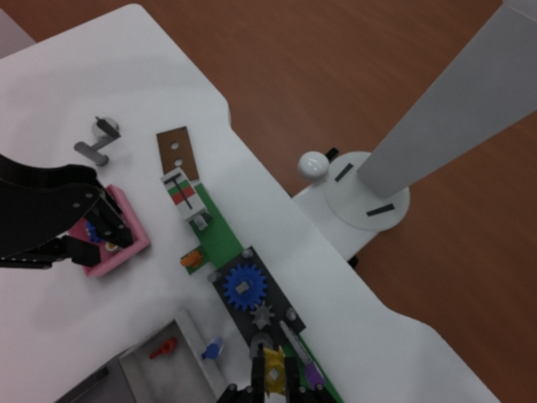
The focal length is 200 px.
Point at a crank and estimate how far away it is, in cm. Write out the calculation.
Position in the image: (86, 149)
Edge pixels: (87, 158), (114, 128)
Size in pixels = sqrt((114 - 87)^2 + (158 - 128)^2) = 40 px
True size ≈ 6.1 cm
Distance from the camera = focal length * true size / size in pixels = 200 * 6.1 / 40 = 30.5 cm
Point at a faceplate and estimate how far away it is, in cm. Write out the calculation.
Position in the image: (192, 170)
Edge pixels: (160, 160), (192, 152)
Size in pixels = sqrt((192 - 160)^2 + (160 - 152)^2) = 33 px
True size ≈ 5.2 cm
Distance from the camera = focal length * true size / size in pixels = 200 * 5.2 / 33 = 31.5 cm
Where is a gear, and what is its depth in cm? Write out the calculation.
Position in the image: (252, 282)
Edge pixels: (228, 289), (263, 283)
Size in pixels = sqrt((263 - 228)^2 + (289 - 283)^2) = 36 px
True size ≈ 3.8 cm
Distance from the camera = focal length * true size / size in pixels = 200 * 3.8 / 36 = 21.1 cm
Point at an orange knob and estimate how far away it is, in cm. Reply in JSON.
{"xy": [193, 258], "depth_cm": 22.1}
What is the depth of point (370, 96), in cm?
130.9
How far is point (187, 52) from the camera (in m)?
1.45
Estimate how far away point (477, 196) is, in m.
1.08
